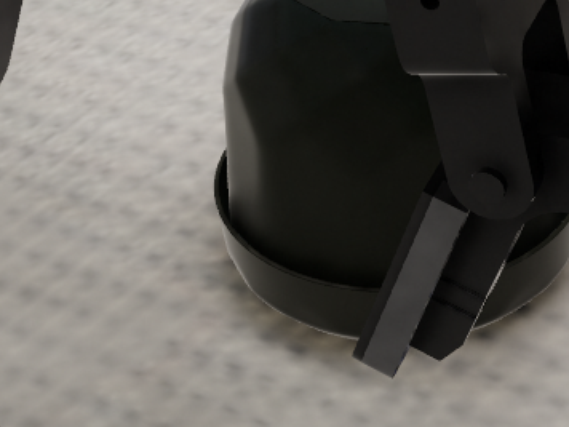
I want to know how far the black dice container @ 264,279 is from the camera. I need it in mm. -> Maybe 463 millimetres.
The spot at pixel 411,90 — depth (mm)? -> 429 millimetres, roughly.
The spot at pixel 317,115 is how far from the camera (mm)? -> It's roughly 433 millimetres from the lens.
